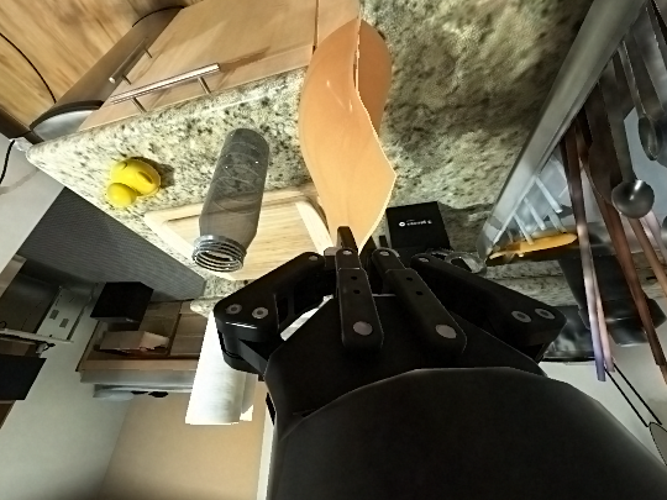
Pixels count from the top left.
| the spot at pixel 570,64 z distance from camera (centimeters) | 26 |
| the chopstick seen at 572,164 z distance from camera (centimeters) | 28 |
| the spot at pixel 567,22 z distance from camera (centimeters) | 28 |
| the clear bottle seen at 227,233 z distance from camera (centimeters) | 26 |
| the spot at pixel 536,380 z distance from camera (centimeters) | 4 |
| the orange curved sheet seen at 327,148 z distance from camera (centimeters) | 14 |
